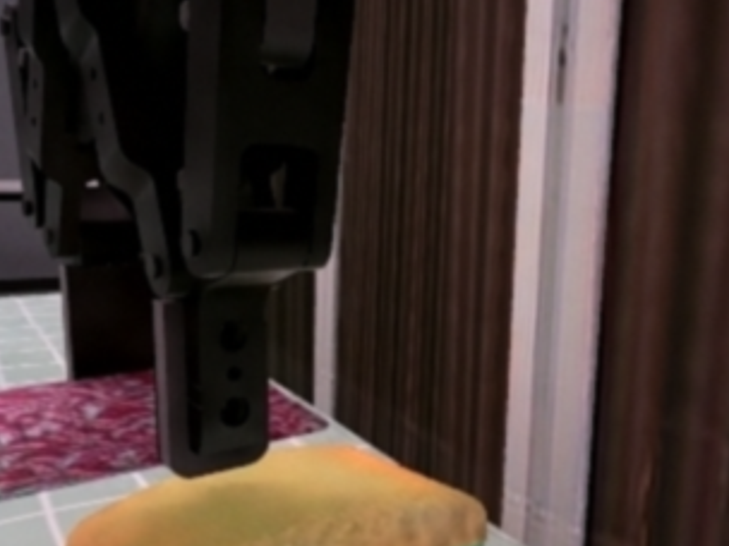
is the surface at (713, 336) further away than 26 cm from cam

yes

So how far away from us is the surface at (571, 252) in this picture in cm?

43.9 cm

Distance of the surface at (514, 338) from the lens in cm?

47.3 cm

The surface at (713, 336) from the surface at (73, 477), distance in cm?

31.5 cm

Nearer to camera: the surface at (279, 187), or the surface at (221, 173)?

the surface at (221, 173)

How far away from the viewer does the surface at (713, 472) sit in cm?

39.3 cm

